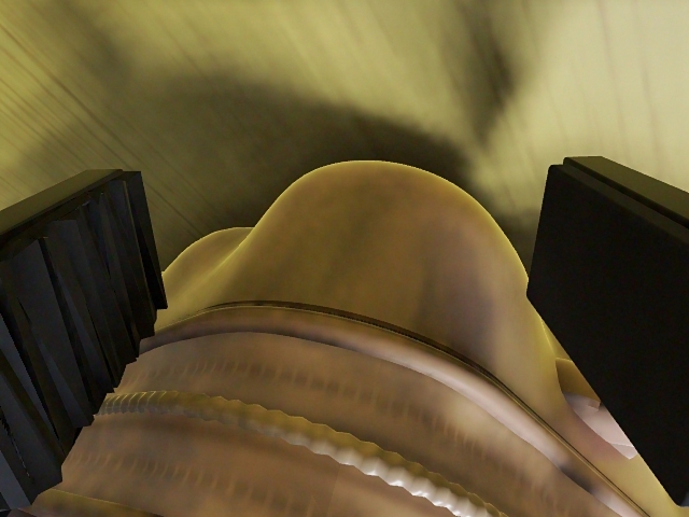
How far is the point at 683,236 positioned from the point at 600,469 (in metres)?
0.073

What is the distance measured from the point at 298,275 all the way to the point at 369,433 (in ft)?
0.093

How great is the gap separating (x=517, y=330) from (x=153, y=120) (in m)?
0.110

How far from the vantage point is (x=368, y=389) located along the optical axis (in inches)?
2.57

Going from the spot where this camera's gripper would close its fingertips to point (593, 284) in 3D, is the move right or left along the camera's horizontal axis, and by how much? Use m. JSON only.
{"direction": "right", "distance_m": 0.036}

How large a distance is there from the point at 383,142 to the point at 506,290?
4.8 cm

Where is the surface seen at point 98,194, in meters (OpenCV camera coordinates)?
(-0.036, -0.009, 0.065)

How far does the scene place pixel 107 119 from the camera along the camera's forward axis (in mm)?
129

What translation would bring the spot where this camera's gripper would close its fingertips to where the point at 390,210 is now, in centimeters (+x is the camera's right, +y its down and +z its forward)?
(0.9, -0.6, 0.2)

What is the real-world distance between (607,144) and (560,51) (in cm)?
2.5

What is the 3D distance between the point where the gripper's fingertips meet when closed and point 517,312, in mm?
39

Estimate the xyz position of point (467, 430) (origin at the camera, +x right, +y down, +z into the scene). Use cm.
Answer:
(1.9, 2.7, 7.0)

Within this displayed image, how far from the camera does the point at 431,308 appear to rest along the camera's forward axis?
0.242ft

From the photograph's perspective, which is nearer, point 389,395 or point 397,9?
point 389,395

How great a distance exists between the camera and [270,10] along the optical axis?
9.3 cm

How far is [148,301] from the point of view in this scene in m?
0.080

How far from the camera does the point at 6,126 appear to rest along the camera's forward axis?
143mm

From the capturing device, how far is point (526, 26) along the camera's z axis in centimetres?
8.4

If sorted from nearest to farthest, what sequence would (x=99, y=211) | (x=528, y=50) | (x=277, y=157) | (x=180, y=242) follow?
(x=99, y=211)
(x=528, y=50)
(x=277, y=157)
(x=180, y=242)

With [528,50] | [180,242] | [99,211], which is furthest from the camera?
[180,242]

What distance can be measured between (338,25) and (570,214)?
0.060 metres

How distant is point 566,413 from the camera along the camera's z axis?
0.312 feet

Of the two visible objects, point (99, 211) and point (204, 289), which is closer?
point (99, 211)

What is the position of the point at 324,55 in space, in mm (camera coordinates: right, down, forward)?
(-4, -45, 98)

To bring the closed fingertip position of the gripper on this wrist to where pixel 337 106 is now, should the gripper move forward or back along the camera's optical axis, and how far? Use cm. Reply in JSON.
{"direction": "forward", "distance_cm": 2.4}

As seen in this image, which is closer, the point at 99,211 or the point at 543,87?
the point at 99,211

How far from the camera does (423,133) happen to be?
4.22 inches
